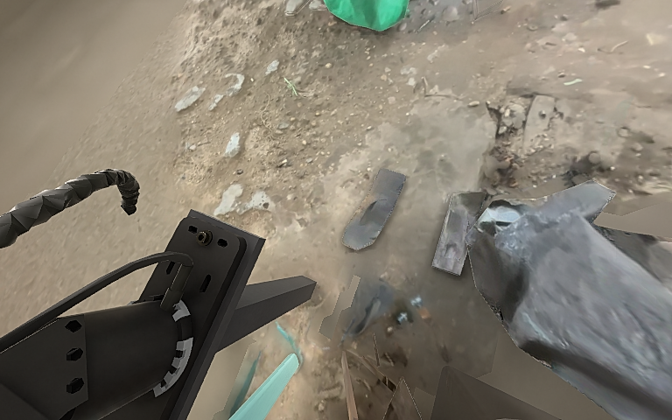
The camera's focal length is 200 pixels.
A gripper closing on the blue-grey flat strip needs an opening of about 0.080 meters.
The blue-grey flat strip has a depth from the camera of 0.535 meters.
The overall length of the blue-grey flat strip works out to 0.237 meters.
